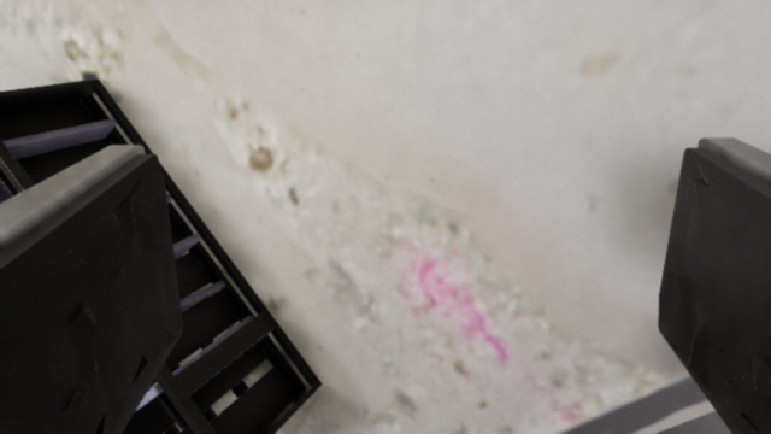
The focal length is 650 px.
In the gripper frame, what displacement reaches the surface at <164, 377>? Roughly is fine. 3 inches to the left / 3 inches down / 3 inches forward
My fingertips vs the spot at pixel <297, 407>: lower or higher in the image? Higher
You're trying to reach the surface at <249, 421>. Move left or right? Left
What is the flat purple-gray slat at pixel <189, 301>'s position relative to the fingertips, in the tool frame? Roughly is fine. 3 inches to the left / 3 inches down / 4 inches forward
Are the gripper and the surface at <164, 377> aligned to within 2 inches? No
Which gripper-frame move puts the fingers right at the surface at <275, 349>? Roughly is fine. 2 inches to the left / 4 inches down / 5 inches forward
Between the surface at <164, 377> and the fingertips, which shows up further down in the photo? The surface at <164, 377>
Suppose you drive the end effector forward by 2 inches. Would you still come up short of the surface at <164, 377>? Yes
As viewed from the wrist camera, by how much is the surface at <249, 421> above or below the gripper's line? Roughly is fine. 4 inches down
